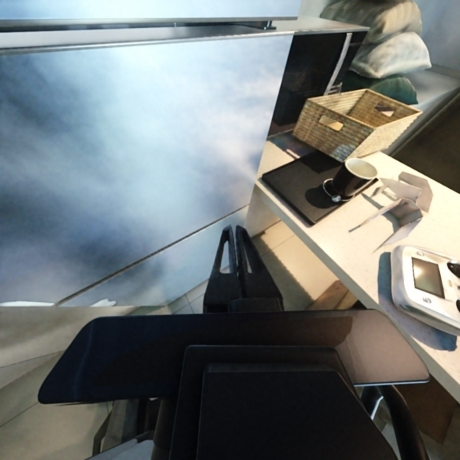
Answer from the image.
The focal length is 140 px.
**Question:** Say whether point (263, 80) is less than 40 centimetres from the pincer tips. Answer yes or no.
**Answer:** yes

**Question:** I need to line up with point (134, 55). How far sideways?
**Answer:** left: 9.1 centimetres

**Question:** Would the gripper still be short of point (53, 229) after advancing 10 centimetres in the direction it points? Answer yes or no.
**Answer:** no

